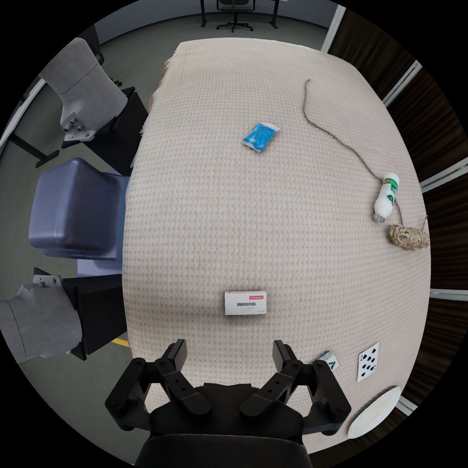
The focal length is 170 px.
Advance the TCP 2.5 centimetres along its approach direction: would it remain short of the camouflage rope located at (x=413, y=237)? Yes.
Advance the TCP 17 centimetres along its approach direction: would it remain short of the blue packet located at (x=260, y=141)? No.
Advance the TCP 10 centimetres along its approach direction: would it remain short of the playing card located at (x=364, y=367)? No.
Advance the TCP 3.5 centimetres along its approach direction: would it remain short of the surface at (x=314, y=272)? Yes.
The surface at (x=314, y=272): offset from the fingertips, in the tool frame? Right by 12.5 centimetres / up by 5.9 centimetres / forward by 8.6 centimetres.
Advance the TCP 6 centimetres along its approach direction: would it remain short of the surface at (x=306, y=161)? Yes.
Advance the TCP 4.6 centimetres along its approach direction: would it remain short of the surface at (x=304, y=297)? Yes.
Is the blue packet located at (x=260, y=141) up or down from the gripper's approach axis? Up.
